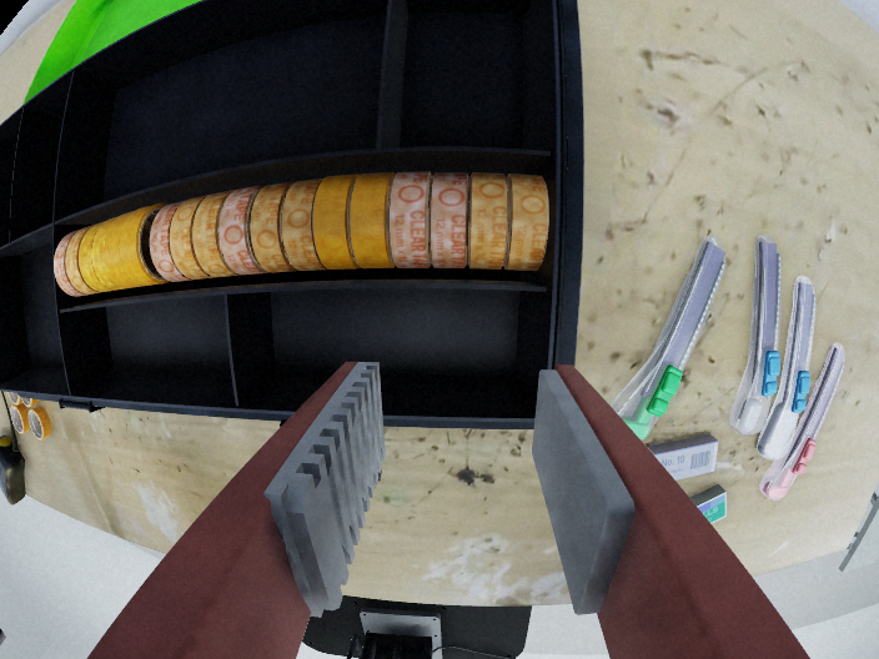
**you're the gripper. is the clear cutter at (754, 383) less than 500mm from your fingertips?**
yes

**you're the gripper. is pixel (69, 295) less than 100mm from your fingertips?**
no

